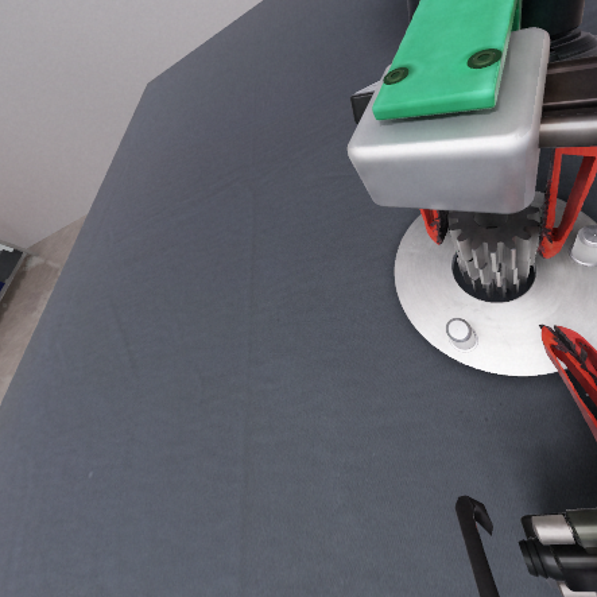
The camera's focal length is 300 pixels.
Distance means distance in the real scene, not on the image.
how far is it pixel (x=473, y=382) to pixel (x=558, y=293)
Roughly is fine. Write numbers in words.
Eight centimetres

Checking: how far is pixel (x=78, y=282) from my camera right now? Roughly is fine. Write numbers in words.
Fifty-four centimetres

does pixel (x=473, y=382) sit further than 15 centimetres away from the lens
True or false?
True

